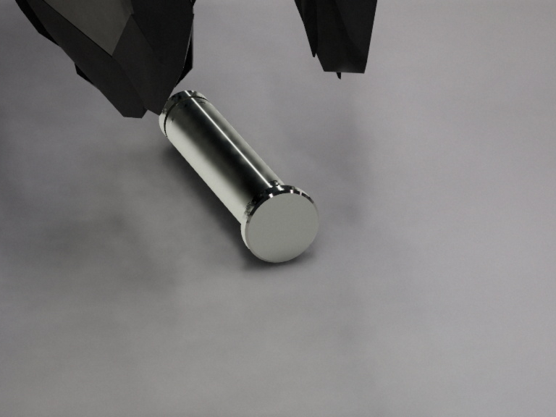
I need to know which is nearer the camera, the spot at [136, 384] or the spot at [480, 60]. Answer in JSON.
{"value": "spot at [136, 384]"}
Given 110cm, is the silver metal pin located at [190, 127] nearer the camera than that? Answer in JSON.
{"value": true}
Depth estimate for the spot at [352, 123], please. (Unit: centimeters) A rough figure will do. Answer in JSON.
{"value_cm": 65}
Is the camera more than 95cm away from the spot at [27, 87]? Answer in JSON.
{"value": false}
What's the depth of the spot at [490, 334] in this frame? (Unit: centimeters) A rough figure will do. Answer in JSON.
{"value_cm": 57}
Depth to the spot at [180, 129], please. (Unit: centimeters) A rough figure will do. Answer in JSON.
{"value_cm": 63}
